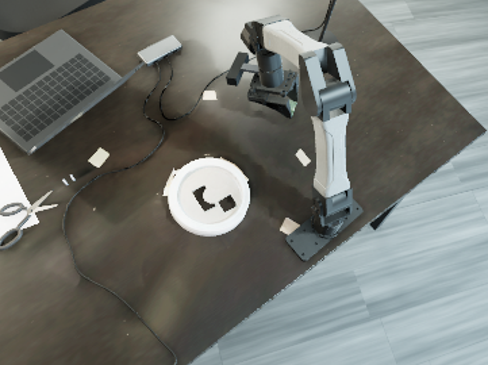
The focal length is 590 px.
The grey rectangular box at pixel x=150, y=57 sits 151 centimetres from the camera.
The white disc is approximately 18 centimetres in width.
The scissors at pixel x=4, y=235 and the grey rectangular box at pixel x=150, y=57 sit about 54 centimetres from each other.
